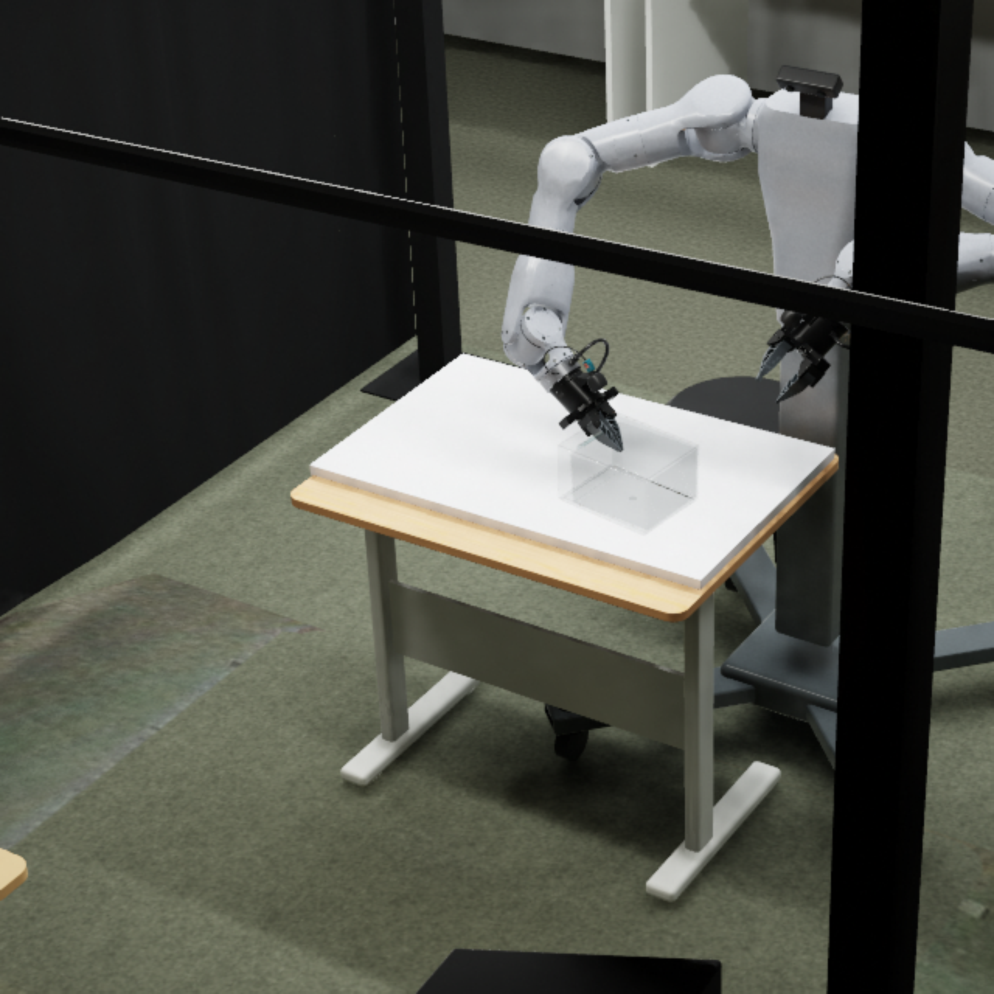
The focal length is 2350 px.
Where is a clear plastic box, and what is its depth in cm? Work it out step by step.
Pixel: (634, 497)
Opposite edges: (557, 444), (695, 500)
Size in pixels = √((695 - 557)² + (500 - 444)²) = 149 px
Physical size ≈ 25.9 cm
Depth = focal length × physical size / size in pixels = 2350 × 25.9 / 149 = 408.5 cm
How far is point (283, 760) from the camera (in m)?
4.644
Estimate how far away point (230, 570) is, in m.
5.265
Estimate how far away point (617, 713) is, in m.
4.267
